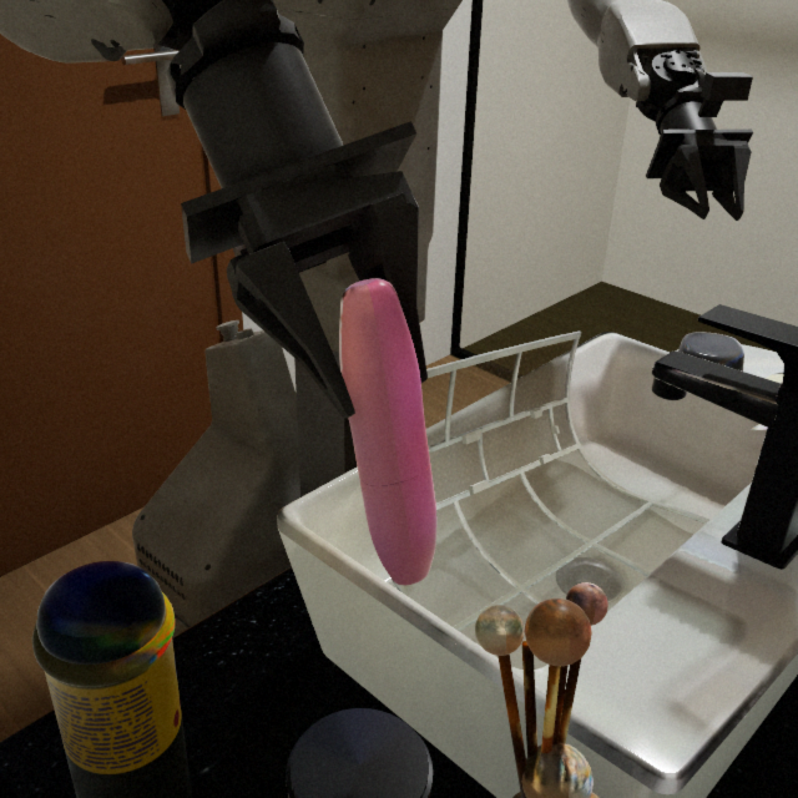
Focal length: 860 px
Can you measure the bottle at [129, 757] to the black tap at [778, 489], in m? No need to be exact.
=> From the bottle at [129, 757] to the black tap at [778, 489] it is 0.42 metres.
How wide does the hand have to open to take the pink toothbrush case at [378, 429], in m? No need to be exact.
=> For the pink toothbrush case at [378, 429], the width is 0.03 metres.
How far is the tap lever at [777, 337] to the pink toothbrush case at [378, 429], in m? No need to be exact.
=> Straight-line distance, the tap lever at [777, 337] to the pink toothbrush case at [378, 429]: 0.28 metres.
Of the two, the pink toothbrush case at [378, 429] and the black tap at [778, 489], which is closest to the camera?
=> Between the pink toothbrush case at [378, 429] and the black tap at [778, 489], the one more in the foreground is the pink toothbrush case.
